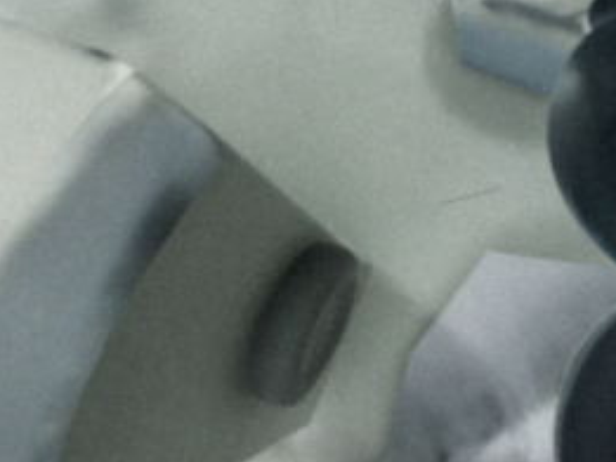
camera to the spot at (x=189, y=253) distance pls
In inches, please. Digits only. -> 6.2
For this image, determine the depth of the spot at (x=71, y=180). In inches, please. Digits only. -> 5.7
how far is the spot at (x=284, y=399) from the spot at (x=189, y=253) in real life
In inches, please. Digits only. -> 3.6
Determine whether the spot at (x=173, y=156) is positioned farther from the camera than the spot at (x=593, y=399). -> No.
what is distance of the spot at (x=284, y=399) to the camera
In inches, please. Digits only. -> 8.9
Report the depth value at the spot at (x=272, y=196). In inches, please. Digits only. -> 7.3
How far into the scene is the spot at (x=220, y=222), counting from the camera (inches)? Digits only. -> 6.5
